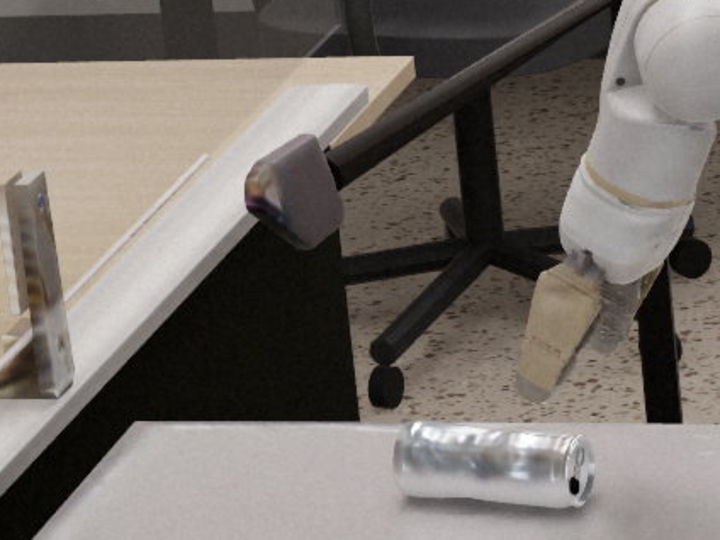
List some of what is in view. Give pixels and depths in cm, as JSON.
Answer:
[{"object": "silver drink can", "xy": [425, 461], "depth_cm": 326.0}]

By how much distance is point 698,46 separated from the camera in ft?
10.01

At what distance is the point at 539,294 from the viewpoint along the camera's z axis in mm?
3181

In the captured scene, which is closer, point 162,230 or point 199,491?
point 199,491

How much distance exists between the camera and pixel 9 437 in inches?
138.87

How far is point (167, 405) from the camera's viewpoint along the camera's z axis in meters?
3.94

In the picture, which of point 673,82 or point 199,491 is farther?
point 199,491

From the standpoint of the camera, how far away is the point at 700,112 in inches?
121.02

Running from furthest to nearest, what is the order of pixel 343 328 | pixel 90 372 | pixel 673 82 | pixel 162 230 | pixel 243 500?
1. pixel 343 328
2. pixel 162 230
3. pixel 90 372
4. pixel 243 500
5. pixel 673 82

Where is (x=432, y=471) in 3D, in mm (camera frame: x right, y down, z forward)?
(51, 142, 3258)

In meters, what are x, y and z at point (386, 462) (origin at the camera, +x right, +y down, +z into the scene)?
(0.019, 0.140, 3.364)

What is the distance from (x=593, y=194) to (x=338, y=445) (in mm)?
365

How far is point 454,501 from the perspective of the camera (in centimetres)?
327.5

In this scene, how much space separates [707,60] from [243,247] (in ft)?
3.73

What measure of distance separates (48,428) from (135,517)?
26.6 centimetres

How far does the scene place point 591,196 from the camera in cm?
314.3

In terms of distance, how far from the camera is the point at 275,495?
332.4 cm

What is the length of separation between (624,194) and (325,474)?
1.185ft
